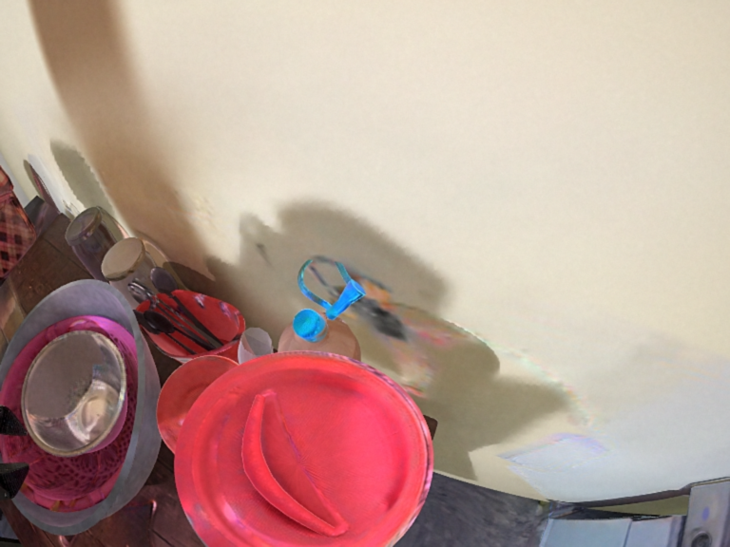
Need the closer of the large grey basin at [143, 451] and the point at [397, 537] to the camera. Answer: The point at [397, 537]
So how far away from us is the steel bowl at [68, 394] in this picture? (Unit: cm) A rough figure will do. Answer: Approx. 30 cm
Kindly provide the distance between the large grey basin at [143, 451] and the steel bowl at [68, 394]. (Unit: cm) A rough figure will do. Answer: Approx. 24 cm
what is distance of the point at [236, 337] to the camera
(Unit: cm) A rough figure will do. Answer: Approx. 30 cm
